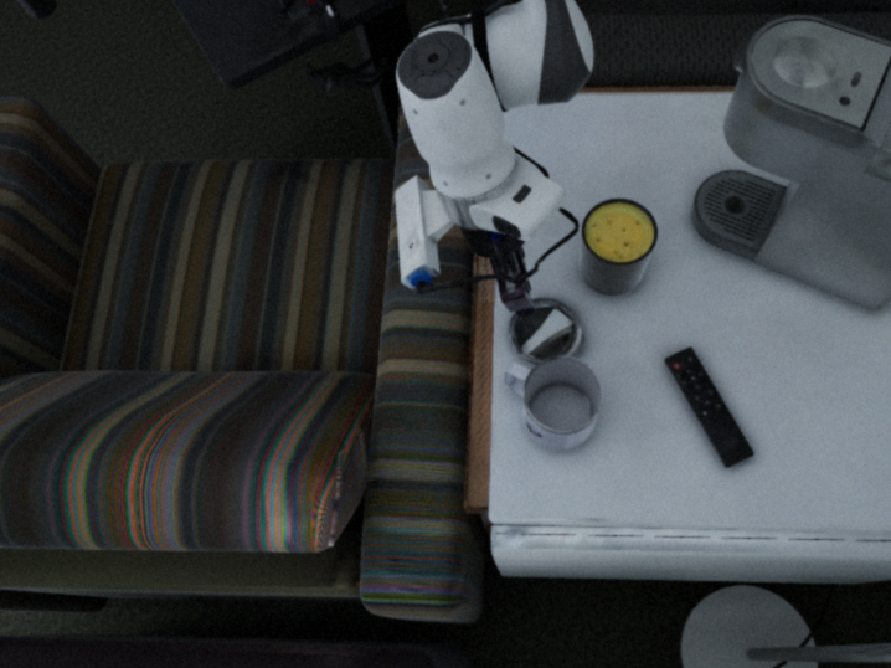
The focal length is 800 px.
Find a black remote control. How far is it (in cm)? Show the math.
Position in the image: (719, 433)
Edge pixels: (677, 352), (740, 461)
Size in the image = √((740 − 677)² + (461 − 352)²) = 126 px
Real size ≈ 15.1 cm
Depth = focal length × real size ÷ size in the image = 800 × 15.1 ÷ 126 = 95.9 cm
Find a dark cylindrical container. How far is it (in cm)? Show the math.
Position in the image: (623, 247)
Edge pixels: (614, 295), (622, 198)
Size in the image = √((622 − 614)² + (295 − 198)²) = 97 px
Real size ≈ 12.5 cm
Depth = focal length × real size ÷ size in the image = 800 × 12.5 ÷ 97 = 103.1 cm
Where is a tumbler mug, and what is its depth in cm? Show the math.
Position in the image: (554, 414)
Edge pixels: (523, 408), (602, 396)
Size in the image = √((602 − 523)² + (408 − 396)²) = 80 px
Real size ≈ 9.0 cm
Depth = focal length × real size ÷ size in the image = 800 × 9.0 ÷ 80 = 90.0 cm
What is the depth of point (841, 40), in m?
0.79
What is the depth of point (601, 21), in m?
1.25
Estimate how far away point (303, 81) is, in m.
2.01
